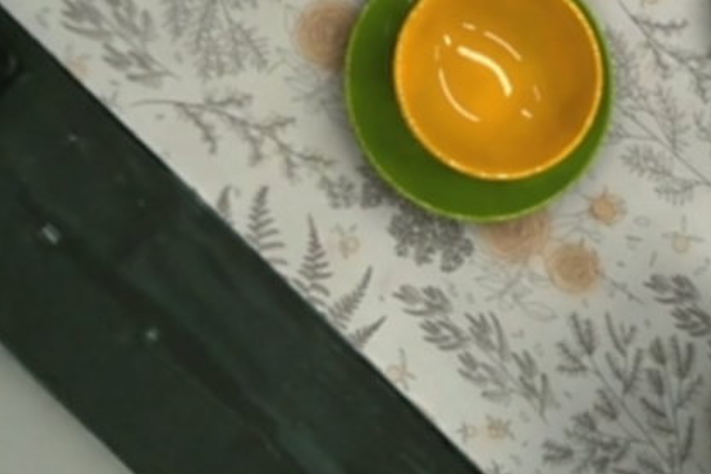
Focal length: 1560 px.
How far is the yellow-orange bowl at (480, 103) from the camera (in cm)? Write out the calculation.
Physical size ≈ 11.1 cm
Edges: (424, 146), (570, 0)
Size in pixels = √((570 − 424)² + (146 − 0)²) = 206 px
Distance from the camera = focal length × physical size / size in pixels = 1560 × 11.1 / 206 = 84.1 cm
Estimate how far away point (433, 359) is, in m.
0.848
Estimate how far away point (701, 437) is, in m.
0.870
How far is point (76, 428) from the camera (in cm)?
80.9
